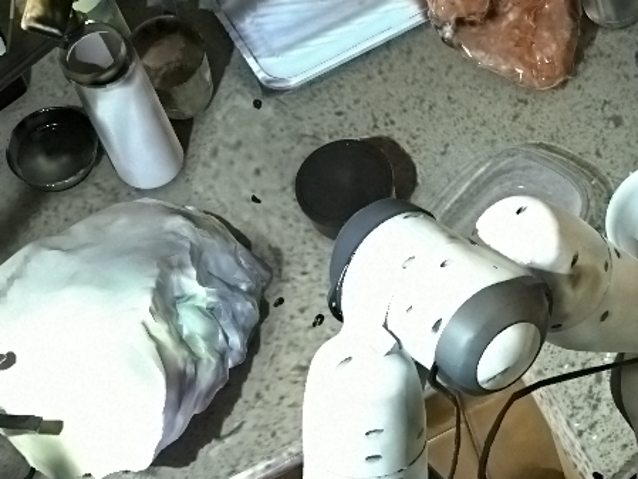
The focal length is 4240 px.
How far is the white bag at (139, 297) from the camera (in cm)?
443.6
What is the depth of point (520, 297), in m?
3.674
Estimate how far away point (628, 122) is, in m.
4.560
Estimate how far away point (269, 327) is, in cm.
447.8
